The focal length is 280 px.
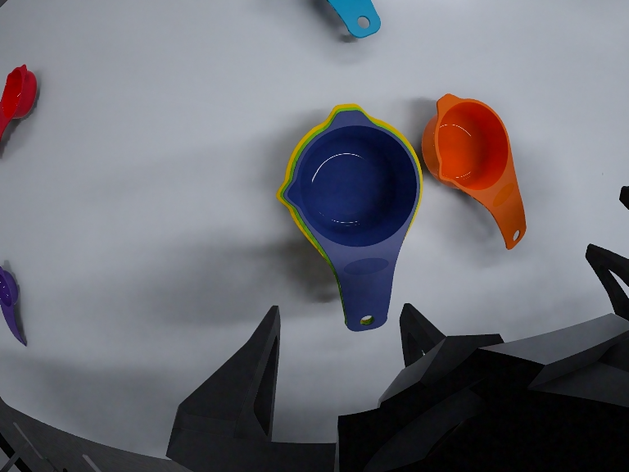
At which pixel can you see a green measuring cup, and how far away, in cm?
[306, 141], 15.4 cm

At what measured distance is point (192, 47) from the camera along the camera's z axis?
186mm

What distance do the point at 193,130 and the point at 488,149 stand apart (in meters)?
0.245

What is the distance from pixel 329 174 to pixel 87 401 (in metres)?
0.439

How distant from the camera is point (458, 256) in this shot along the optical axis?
23.0 centimetres

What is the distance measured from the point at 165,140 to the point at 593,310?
0.574m

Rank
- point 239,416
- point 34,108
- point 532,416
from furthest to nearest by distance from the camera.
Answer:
point 34,108 → point 239,416 → point 532,416

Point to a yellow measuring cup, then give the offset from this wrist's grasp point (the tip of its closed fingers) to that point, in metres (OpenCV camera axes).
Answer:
[292, 215], offset (-0.027, -0.051, 0.025)

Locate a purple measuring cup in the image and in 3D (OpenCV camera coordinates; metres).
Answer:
(7,281), at (-0.387, 0.057, 0.198)

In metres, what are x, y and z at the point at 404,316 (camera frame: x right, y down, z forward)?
(0.046, 0.041, 0.134)

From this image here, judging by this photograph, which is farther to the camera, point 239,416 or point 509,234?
point 509,234

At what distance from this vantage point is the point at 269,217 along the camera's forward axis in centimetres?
21.7

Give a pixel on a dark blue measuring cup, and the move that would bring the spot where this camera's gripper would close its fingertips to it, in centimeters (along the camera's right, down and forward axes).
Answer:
(375,186), offset (3.1, -7.5, 6.2)

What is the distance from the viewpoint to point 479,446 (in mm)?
12

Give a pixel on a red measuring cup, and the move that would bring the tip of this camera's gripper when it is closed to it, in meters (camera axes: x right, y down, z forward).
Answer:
(28, 102), offset (-0.321, -0.183, 0.024)

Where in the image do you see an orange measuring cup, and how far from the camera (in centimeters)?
(470,138), 20.7 centimeters

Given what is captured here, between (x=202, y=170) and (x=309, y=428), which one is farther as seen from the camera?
(x=309, y=428)

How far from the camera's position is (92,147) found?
19.7 cm

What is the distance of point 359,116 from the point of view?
149mm

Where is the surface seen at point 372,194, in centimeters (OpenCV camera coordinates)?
(4.2, -3.0, 20.1)

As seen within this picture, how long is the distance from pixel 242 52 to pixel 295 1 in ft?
0.220

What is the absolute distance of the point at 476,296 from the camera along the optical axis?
23.9 cm

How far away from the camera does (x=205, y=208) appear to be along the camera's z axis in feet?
0.702
